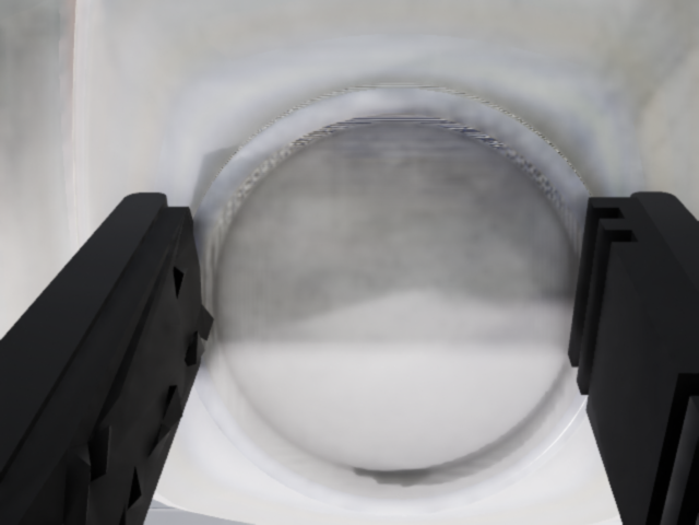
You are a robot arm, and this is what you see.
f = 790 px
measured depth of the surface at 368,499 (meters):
0.075
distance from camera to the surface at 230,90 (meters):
0.073
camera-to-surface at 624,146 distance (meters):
0.073
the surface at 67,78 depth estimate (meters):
0.130
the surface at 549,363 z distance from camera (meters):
0.074
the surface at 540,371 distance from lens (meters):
0.074
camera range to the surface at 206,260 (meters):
0.071
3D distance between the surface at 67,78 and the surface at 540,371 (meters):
0.094
